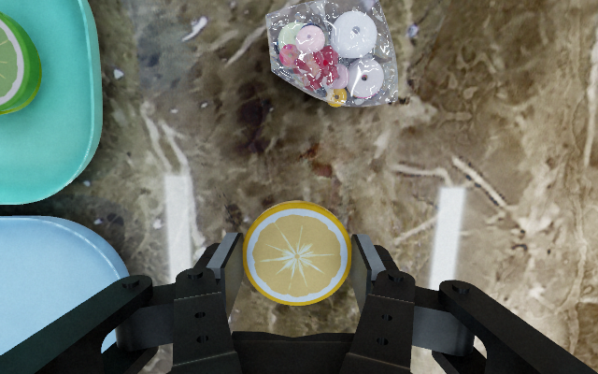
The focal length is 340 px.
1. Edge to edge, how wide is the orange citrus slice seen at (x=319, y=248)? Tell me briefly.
That'd be about 4.9 cm.
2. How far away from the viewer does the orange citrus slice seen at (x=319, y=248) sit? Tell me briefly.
Approximately 15.3 cm.
